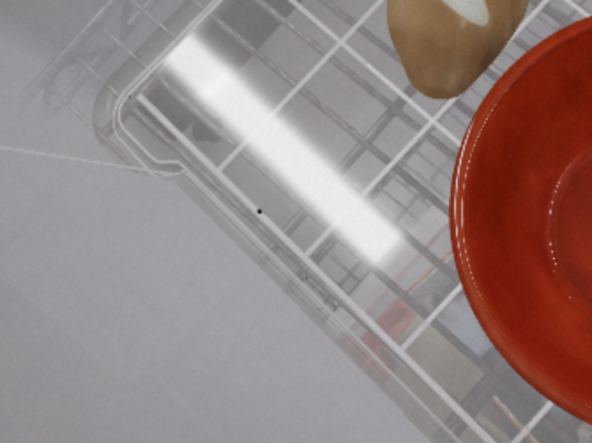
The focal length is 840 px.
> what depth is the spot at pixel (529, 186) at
33.7 centimeters.
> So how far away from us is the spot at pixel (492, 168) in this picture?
32.1 centimeters.
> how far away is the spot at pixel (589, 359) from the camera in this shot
31.4 centimeters.
